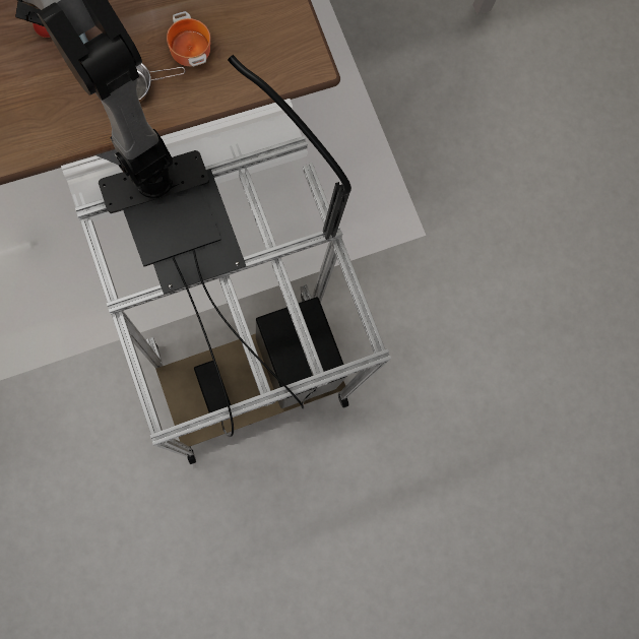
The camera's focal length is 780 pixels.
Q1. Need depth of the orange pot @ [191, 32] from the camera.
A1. about 1.56 m

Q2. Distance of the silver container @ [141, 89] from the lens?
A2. about 1.53 m

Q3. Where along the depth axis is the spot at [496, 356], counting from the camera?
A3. about 2.23 m

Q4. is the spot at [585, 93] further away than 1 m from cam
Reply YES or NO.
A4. YES

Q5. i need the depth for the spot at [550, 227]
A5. about 2.32 m

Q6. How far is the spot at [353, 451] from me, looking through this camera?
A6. about 2.14 m

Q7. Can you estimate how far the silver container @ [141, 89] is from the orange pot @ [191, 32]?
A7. about 0.16 m

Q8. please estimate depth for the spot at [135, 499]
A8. about 2.06 m

